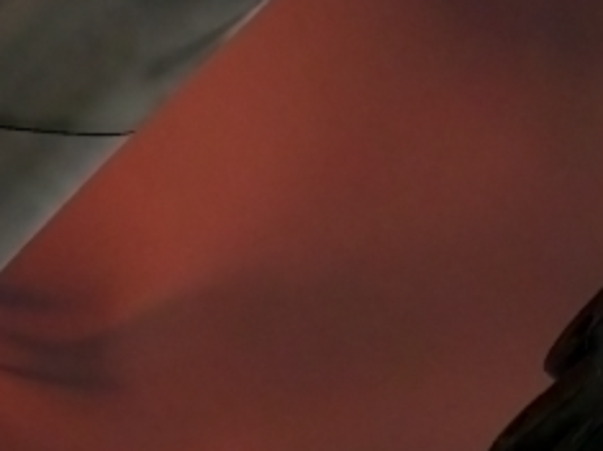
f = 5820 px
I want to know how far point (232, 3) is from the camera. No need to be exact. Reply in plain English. Roughly 59 cm from the viewpoint.
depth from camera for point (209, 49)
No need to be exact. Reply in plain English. About 59 cm.
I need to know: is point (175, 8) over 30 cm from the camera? yes
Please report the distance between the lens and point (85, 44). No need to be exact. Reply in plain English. I'd estimate 58 cm.
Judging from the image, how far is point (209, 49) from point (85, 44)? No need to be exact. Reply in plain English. They're about 2 cm apart.
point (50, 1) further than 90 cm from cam no
